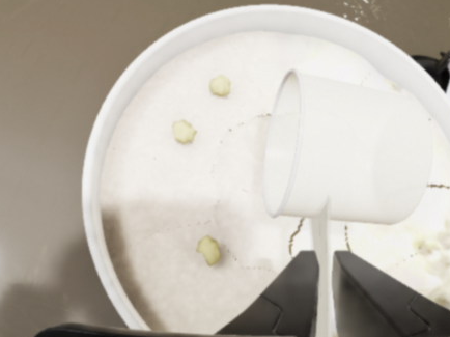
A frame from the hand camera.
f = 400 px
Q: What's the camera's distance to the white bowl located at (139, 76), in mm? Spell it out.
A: One hundred forty-one millimetres
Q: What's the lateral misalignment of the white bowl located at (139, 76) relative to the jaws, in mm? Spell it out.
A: Sixty-five millimetres left
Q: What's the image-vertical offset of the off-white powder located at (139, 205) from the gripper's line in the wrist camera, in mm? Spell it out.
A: Seven millimetres up
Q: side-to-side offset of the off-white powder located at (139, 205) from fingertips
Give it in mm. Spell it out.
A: Sixty-one millimetres left
